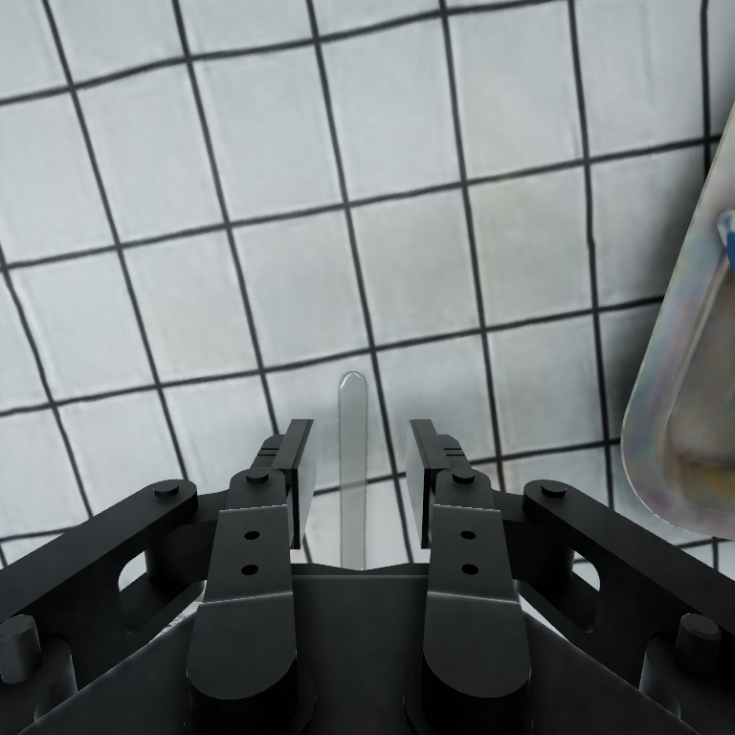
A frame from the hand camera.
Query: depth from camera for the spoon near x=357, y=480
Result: 17.7 cm.
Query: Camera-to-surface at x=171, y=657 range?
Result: Its depth is about 6.7 cm.
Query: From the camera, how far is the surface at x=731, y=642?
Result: About 7.0 cm from the camera.
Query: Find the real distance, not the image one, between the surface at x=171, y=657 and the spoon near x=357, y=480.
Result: My estimate is 11.2 cm.
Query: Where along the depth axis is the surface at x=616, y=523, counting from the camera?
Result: Close to 9.7 cm.
